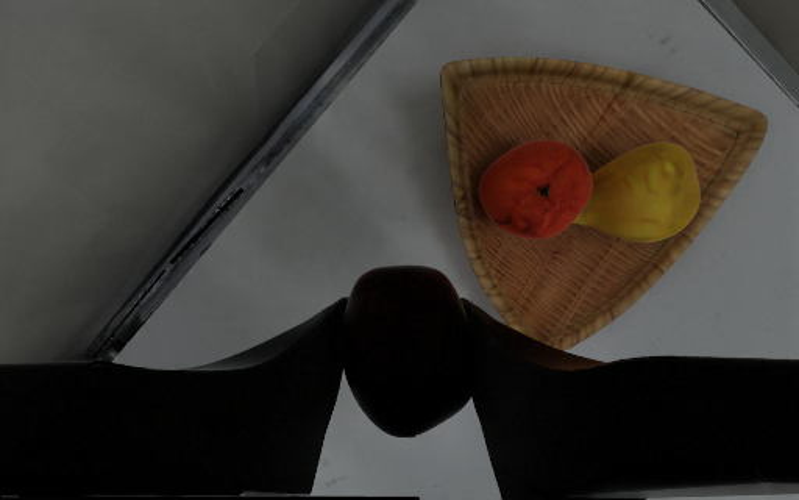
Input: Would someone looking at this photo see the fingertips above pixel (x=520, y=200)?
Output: no
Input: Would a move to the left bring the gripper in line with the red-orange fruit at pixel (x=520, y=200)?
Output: no
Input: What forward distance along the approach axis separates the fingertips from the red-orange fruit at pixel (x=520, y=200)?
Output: 4.9 cm
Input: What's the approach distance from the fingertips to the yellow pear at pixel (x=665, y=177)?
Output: 5.7 cm
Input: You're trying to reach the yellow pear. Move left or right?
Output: right
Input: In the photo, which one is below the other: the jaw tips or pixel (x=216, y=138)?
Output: the jaw tips
